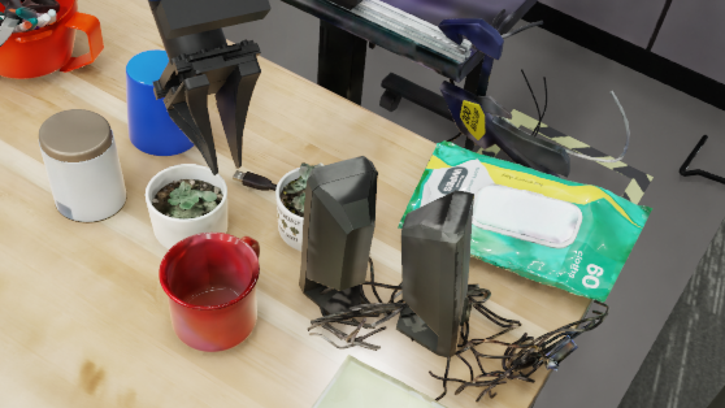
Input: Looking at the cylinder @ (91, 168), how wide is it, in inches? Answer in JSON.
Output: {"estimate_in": 2.8}
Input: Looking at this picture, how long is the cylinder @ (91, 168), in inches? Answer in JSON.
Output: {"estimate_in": 4.6}
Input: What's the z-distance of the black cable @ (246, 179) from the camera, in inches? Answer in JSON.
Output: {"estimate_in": 36.4}
